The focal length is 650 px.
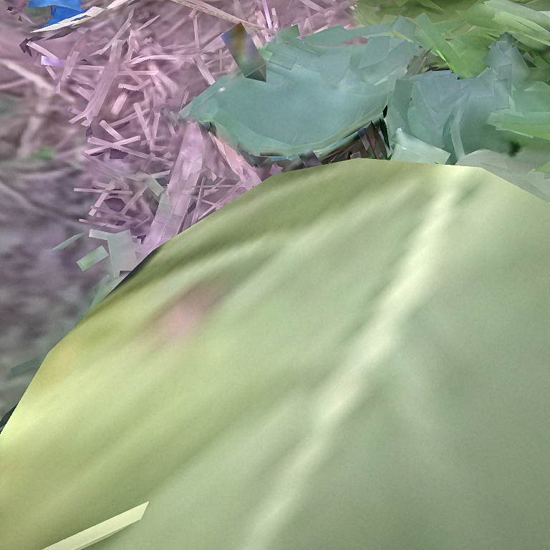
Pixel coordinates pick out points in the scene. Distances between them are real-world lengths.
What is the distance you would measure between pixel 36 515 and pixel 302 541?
0.047 m

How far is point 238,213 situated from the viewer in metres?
0.133

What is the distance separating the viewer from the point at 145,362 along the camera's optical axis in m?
0.109

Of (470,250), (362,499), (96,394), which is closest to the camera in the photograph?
(362,499)

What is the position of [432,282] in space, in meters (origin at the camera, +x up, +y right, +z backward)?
(-0.001, 0.021, -0.087)

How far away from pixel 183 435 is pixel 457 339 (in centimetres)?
4.1

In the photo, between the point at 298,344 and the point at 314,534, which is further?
the point at 298,344

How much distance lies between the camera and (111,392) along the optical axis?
0.107 m

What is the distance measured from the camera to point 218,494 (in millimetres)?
79

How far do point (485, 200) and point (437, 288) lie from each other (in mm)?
18

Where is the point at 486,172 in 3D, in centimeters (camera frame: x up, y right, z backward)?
(1.6, 3.2, -9.9)

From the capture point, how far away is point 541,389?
0.063 metres

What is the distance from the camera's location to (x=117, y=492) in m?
0.089

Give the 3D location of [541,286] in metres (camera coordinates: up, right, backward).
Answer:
(-0.001, 0.031, -0.075)

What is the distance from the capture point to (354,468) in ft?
0.230

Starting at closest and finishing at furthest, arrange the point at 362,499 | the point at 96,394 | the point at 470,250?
1. the point at 362,499
2. the point at 470,250
3. the point at 96,394

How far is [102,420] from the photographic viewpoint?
0.103 meters

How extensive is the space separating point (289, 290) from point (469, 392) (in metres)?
0.041

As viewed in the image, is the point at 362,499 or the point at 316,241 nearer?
the point at 362,499

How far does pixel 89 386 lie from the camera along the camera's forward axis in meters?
0.111

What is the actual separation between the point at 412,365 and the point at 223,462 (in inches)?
1.07
